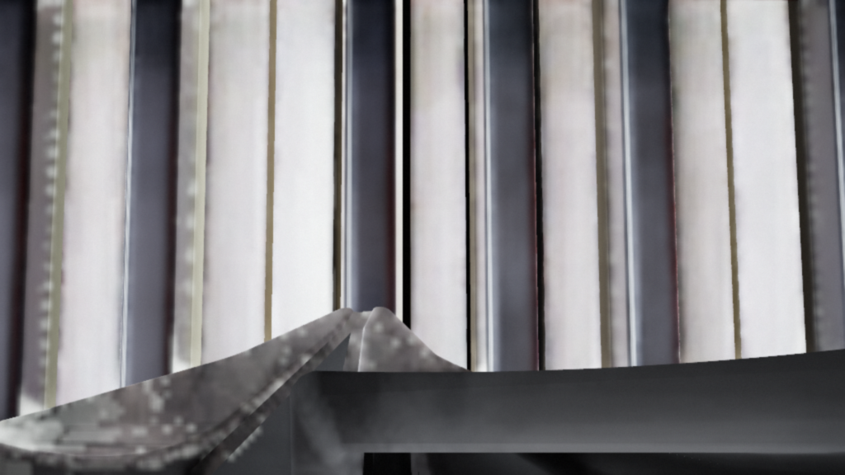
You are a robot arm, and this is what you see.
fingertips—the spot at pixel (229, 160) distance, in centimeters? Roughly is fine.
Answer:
10 cm
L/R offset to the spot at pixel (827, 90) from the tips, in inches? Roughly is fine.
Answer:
Right: 3 in
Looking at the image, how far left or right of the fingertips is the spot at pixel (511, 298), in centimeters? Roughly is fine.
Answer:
Right: 2 cm
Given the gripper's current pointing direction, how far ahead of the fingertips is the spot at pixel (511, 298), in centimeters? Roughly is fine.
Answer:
6 cm
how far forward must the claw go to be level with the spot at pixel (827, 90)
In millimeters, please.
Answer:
92 mm
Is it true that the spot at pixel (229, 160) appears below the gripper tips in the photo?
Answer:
No
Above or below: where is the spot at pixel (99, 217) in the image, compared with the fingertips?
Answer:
Above
